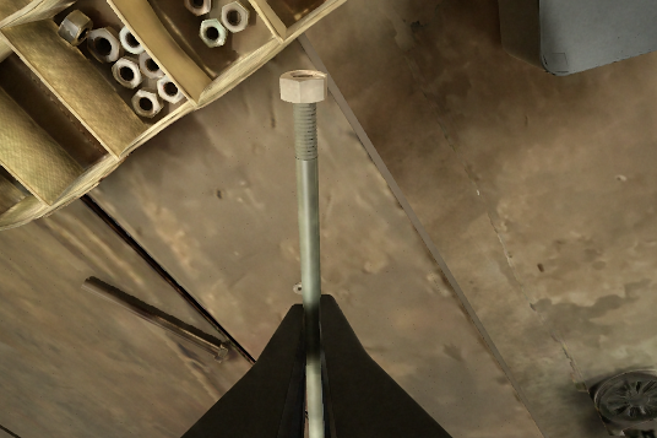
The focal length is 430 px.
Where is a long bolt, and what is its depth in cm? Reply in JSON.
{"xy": [119, 302], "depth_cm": 27.3}
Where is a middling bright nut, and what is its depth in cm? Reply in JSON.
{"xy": [222, 38], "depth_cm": 19.4}
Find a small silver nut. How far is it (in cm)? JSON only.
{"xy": [139, 75], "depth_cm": 20.1}
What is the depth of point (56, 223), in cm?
25.3
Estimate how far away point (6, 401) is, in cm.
33.1
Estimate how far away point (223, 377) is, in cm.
31.9
